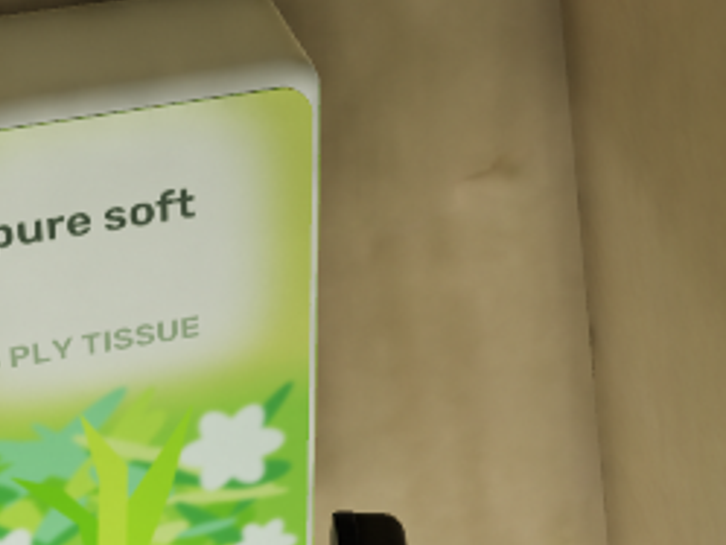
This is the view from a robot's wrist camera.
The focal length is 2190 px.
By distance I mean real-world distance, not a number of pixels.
**Question:** Distance of the spot at pixel column 570, row 240 relative to the spot at pixel column 106, row 298?
**Answer:** 74mm.

**Question:** Which is the closer of the two, the spot at pixel column 570, row 240 or the spot at pixel column 106, row 298?
**Answer:** The spot at pixel column 106, row 298.

**Question:** Range to the spot at pixel column 418, row 80?
**Answer:** 269mm.

**Question:** For the spot at pixel column 409, row 528 and the spot at pixel column 51, row 74, which is farther from the camera?
**Answer:** The spot at pixel column 409, row 528.

**Question:** The spot at pixel column 135, row 106 — depth?
**Answer:** 230mm.

